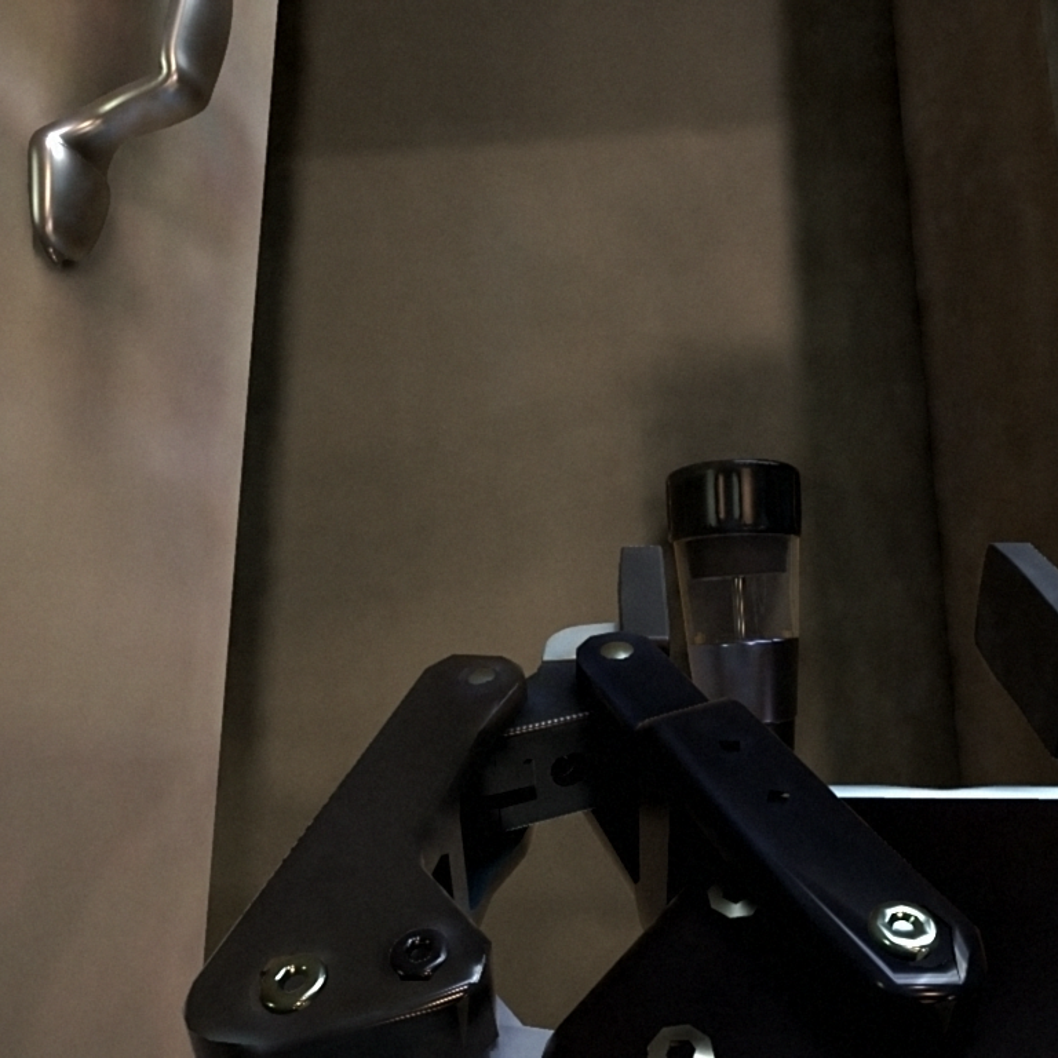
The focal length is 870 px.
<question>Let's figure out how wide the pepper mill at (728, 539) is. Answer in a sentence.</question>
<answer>A gripper closing on the pepper mill at (728, 539) needs an opening of about 5.4cm.</answer>
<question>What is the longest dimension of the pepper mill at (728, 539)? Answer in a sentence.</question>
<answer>The length of the pepper mill at (728, 539) is about 7.6cm.</answer>
